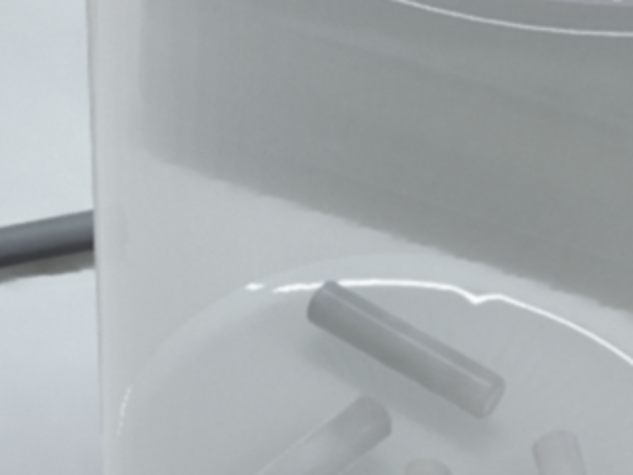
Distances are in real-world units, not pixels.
A straight line from pixel (50, 20) to pixel (70, 142) would be 0.028 m long.
The z-distance from the camera to pixel (66, 468) is 0.381 m.
The distance between the lens and pixel (8, 280) is 0.405 m.
As far as I can tell, pixel (70, 142) is 0.427 m from the camera.
In this image, the depth of pixel (6, 168) is roughly 0.422 m.
Seen from the camera, pixel (50, 20) lies at a depth of 0.446 m.
The camera sees pixel (84, 268) at a depth of 0.408 m.
Relative to the camera, pixel (14, 260) sits at a depth of 0.403 m.
